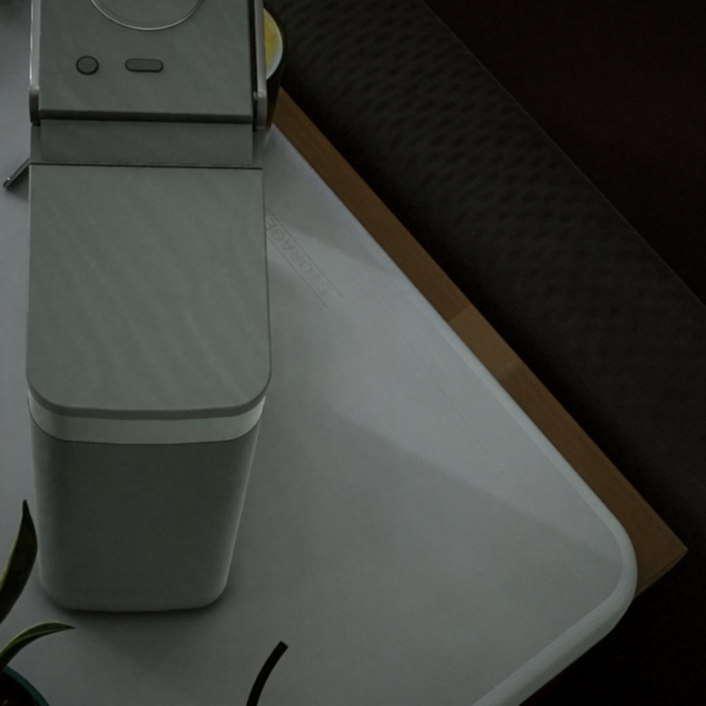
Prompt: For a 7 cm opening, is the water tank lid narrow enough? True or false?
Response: false

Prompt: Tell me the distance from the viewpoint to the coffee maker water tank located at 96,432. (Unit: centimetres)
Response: 83.8 cm

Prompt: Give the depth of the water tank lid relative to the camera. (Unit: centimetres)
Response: 83.3 cm

